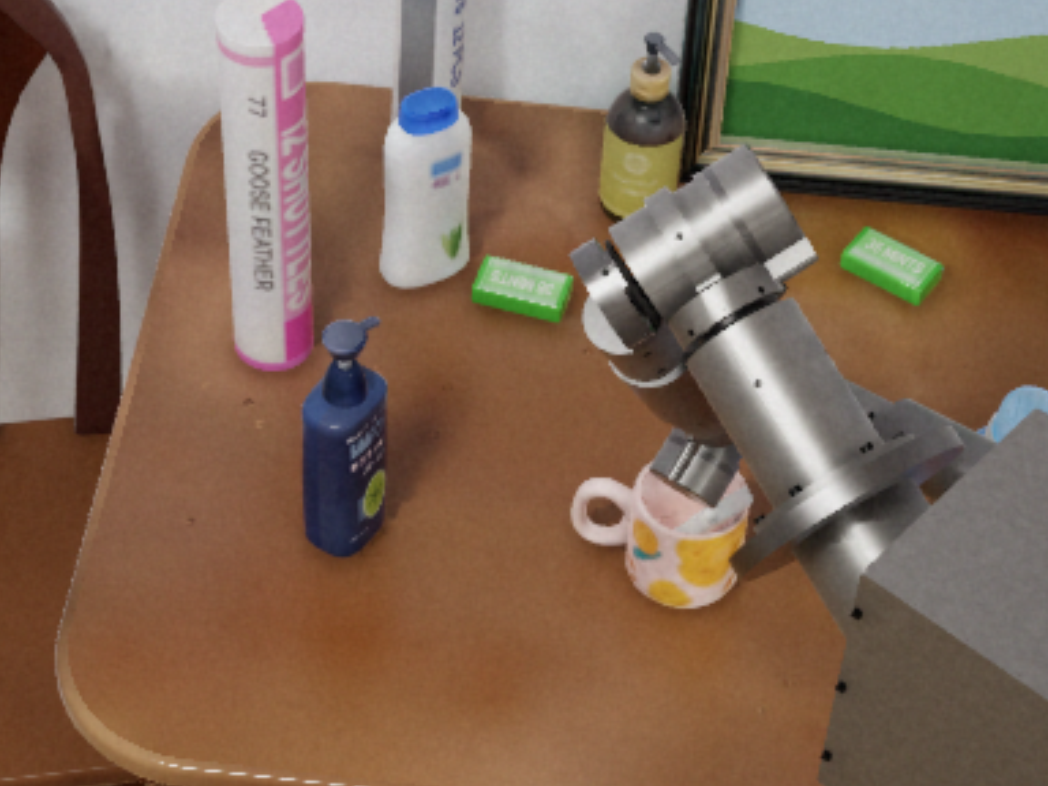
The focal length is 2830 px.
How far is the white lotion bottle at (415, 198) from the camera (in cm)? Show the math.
Real size ~ 7.5 cm
Endpoints: (385, 198), (466, 200)
Size in the image = sqrt((466 - 385)**2 + (200 - 198)**2) = 81 px
Distance from the camera = focal length * real size / size in the image = 2830 * 7.5 / 81 = 262.0 cm
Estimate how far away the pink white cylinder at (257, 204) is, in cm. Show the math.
Real size ~ 6.9 cm
Endpoints: (226, 205), (308, 203)
Size in the image = sqrt((308 - 226)**2 + (205 - 203)**2) = 82 px
Distance from the camera = focal length * real size / size in the image = 2830 * 6.9 / 82 = 238.1 cm
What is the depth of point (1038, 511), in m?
1.68
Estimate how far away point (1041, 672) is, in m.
1.60
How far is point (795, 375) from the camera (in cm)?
178.5
